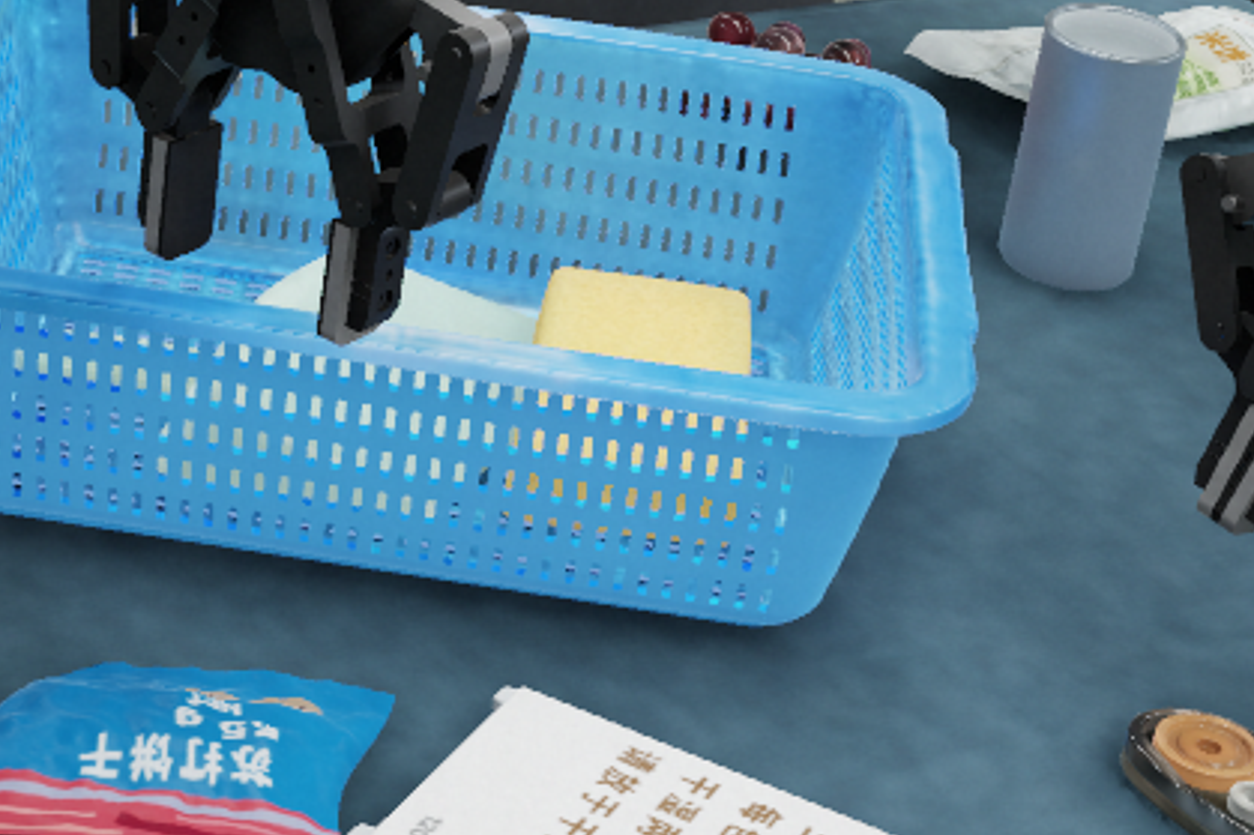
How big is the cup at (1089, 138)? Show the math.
Physical size ≈ 11.1 cm
Edge pixels: (1054, 287), (1122, 6)
Size in pixels = √((1122 - 1054)² + (287 - 6)²) = 289 px
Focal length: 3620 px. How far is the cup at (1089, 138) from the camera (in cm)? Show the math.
Distance from the camera = focal length · physical size / size in pixels = 3620 · 11.1 / 289 = 139.0 cm
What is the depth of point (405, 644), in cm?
111.5
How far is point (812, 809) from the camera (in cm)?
103.4
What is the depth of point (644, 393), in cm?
106.2
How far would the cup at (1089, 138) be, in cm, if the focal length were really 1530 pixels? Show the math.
Distance from the camera = focal length · physical size / size in pixels = 1530 · 11.1 / 289 = 58.8 cm
